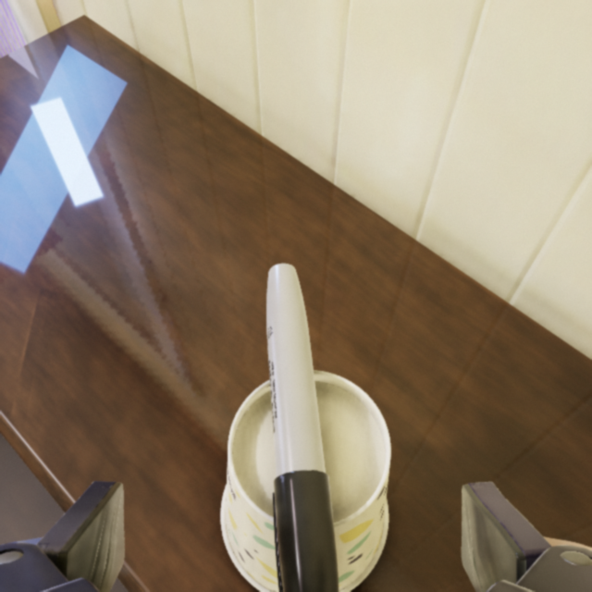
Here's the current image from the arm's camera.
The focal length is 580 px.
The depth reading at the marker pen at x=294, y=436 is 19.3 centimetres.
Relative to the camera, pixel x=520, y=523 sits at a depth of 12.1 centimetres.
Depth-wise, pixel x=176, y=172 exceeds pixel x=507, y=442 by 10.8 centimetres.
